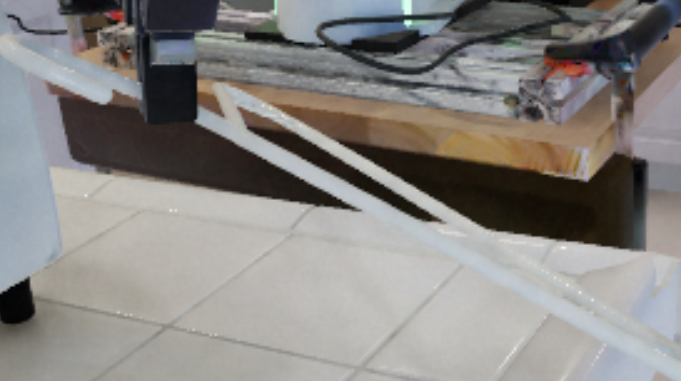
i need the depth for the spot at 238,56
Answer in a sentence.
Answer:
The spot at 238,56 is at a depth of 41.3 inches.
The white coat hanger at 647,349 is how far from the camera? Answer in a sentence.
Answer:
The white coat hanger at 647,349 is at a depth of 15.5 inches.
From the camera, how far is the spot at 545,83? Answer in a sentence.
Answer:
The camera's distance to the spot at 545,83 comes out to 34.7 inches.
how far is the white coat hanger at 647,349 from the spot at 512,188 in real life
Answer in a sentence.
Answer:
The actual distance between the spot at 512,188 and the white coat hanger at 647,349 is close to 20.9 inches.
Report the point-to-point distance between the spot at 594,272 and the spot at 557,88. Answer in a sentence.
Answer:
The Euclidean distance from the spot at 594,272 to the spot at 557,88 measures 13.9 inches.
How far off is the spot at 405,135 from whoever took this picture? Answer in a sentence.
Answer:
The spot at 405,135 appears at a camera distance of 36.7 inches.
